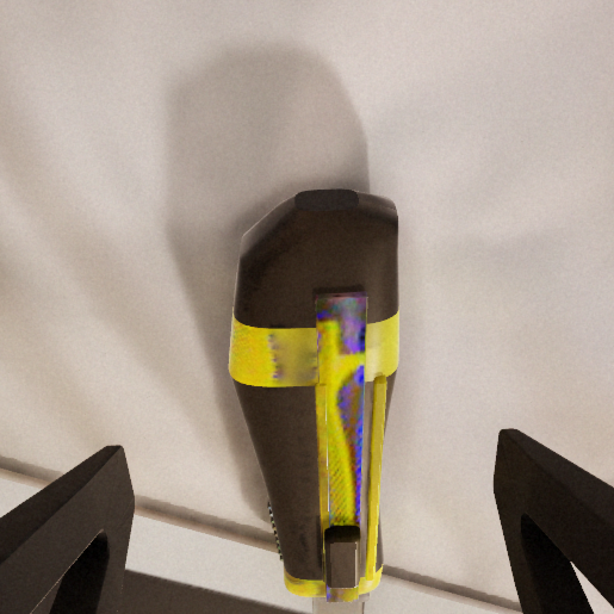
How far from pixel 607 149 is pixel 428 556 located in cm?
15.4

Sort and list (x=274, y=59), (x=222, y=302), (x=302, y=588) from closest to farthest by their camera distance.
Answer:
(x=274, y=59) < (x=222, y=302) < (x=302, y=588)

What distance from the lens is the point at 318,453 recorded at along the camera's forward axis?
149mm

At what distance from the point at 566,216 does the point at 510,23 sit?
44 mm

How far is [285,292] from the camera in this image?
12.1 centimetres

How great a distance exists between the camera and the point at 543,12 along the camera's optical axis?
0.354 ft

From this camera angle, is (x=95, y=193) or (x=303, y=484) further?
(x=303, y=484)

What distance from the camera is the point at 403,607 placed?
23.6 centimetres

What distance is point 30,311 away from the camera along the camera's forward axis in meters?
0.149

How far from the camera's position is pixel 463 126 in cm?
12.1

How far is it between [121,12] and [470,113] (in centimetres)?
6.5

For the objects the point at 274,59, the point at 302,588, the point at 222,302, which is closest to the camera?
the point at 274,59

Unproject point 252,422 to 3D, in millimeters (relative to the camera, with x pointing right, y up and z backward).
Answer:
(-13, -27, -145)

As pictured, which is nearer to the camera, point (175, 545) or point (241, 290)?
point (241, 290)

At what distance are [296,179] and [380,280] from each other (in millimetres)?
27

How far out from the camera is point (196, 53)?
112mm

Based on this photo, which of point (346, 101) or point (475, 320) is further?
point (475, 320)

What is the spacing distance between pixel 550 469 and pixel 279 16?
0.085 meters

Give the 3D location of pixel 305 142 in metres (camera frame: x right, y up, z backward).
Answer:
(0.000, 0.032, -0.123)

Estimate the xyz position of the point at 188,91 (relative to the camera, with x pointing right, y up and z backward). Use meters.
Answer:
(-0.022, 0.040, -0.116)

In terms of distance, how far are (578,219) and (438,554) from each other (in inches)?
5.40

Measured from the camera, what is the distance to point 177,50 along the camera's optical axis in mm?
111

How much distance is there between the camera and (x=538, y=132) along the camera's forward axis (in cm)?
12.2
